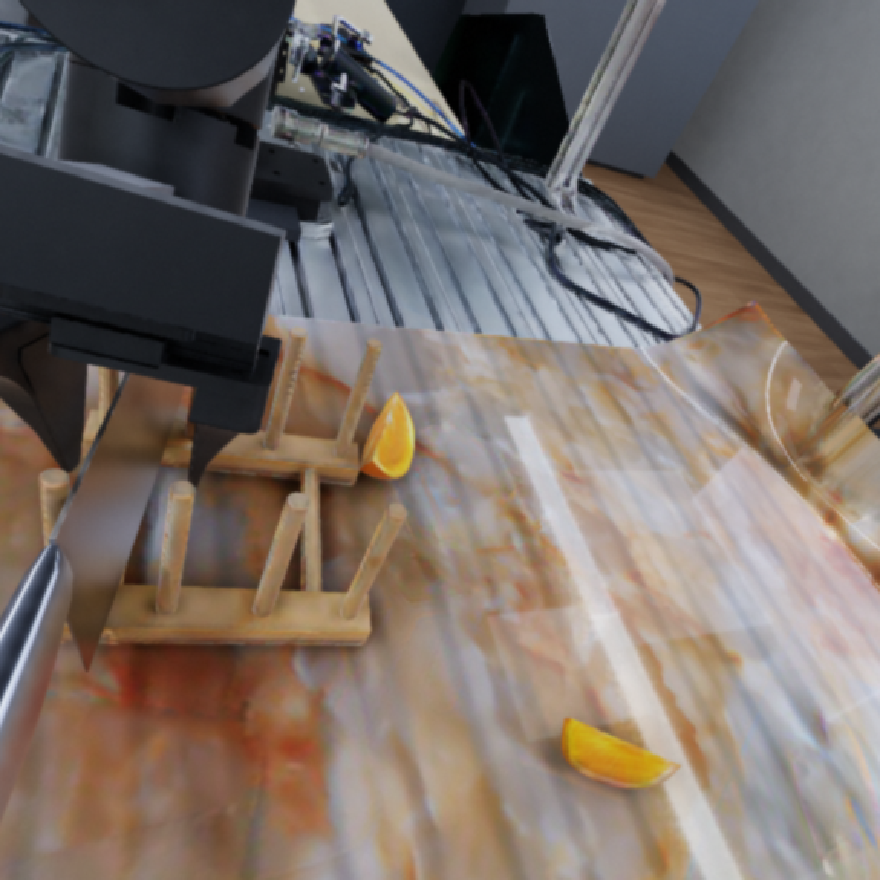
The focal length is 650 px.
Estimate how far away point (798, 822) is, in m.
0.39
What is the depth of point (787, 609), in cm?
51.5
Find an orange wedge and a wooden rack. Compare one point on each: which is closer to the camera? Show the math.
Orange wedge: pixel (588, 746), depth: about 34.7 cm
Wooden rack: pixel (169, 622), depth: about 31.2 cm
Compare the depths: 31.2 < 34.7
Closer to the camera: wooden rack
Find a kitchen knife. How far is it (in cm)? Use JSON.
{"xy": [94, 533], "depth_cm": 27.2}
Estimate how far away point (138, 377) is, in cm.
31.0
